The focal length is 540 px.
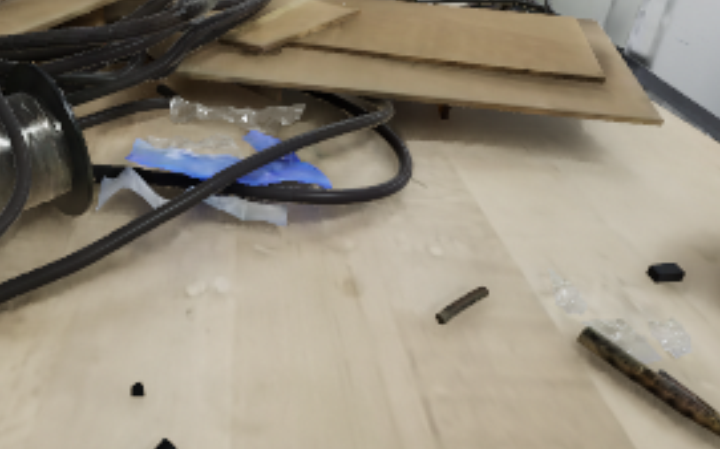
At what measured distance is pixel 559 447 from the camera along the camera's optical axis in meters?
0.142

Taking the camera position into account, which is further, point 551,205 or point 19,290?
point 551,205

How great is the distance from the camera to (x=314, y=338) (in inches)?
6.07

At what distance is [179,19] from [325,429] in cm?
12.9

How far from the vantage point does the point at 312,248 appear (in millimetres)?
185

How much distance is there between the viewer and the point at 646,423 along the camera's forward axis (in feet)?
0.499

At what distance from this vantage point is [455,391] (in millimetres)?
149

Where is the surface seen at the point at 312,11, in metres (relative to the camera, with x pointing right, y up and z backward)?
(-0.027, 0.116, -0.283)

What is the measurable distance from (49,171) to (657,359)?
0.592 ft

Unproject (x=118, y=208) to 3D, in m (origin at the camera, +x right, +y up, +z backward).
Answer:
(-0.089, 0.006, -0.186)

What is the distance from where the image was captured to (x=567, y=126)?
29.2 centimetres

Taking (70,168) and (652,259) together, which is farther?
(652,259)

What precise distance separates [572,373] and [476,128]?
0.145 meters

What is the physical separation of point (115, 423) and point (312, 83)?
6.59 inches

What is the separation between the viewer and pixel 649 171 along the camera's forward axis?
26.2 centimetres

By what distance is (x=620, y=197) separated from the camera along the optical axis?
240mm
